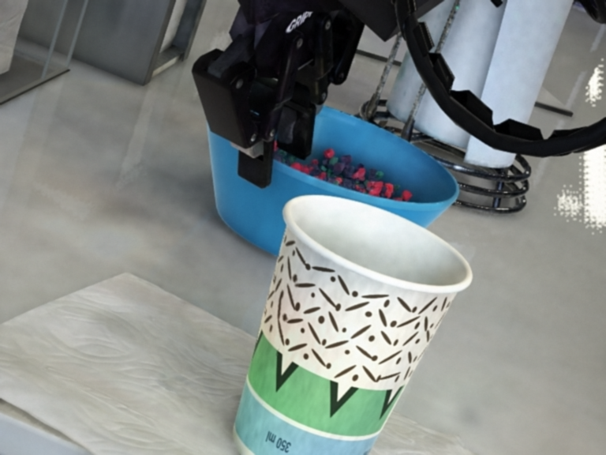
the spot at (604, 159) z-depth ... 1.46 metres
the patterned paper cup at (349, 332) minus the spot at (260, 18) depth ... -0.14 metres
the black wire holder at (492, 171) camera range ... 1.24 metres
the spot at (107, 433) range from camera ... 0.60 metres
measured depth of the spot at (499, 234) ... 1.09 metres
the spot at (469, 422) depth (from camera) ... 0.75 metres
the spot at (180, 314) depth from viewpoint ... 0.74 metres
